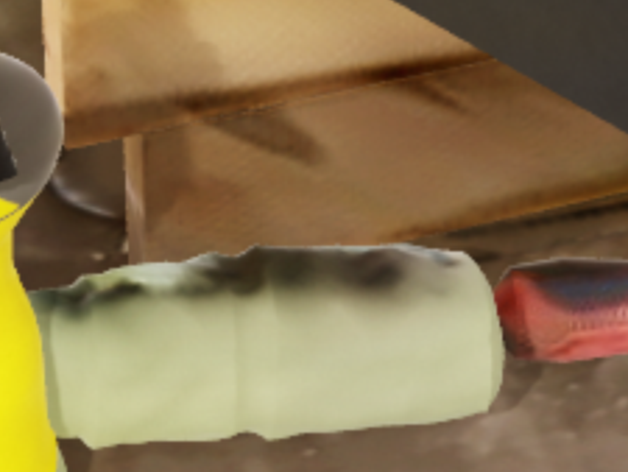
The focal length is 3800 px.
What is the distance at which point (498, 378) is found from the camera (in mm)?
1133

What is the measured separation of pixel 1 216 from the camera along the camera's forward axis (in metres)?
1.04

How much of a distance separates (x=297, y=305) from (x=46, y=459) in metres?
0.09

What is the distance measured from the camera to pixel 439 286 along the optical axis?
1131 millimetres

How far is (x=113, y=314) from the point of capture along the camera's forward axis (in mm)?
1104

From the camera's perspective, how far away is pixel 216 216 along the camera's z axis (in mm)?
1203

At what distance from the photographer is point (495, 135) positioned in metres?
1.23

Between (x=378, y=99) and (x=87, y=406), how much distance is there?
15.3 cm

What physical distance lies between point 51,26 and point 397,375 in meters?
0.15

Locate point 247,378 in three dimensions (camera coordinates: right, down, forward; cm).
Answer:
(-2.0, 4.2, 111.8)

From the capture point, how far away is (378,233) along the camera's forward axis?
4.042 feet

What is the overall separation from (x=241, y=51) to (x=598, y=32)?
54.3 centimetres

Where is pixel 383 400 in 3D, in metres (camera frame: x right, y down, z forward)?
(0.021, 0.049, 1.129)

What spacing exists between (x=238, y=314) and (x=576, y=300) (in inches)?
4.66

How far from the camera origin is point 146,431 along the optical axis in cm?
112.5

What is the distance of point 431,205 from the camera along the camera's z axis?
1.23 m

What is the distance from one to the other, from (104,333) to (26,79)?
89 mm

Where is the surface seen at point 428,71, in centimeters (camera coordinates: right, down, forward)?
(3.6, -5.2, 120.2)
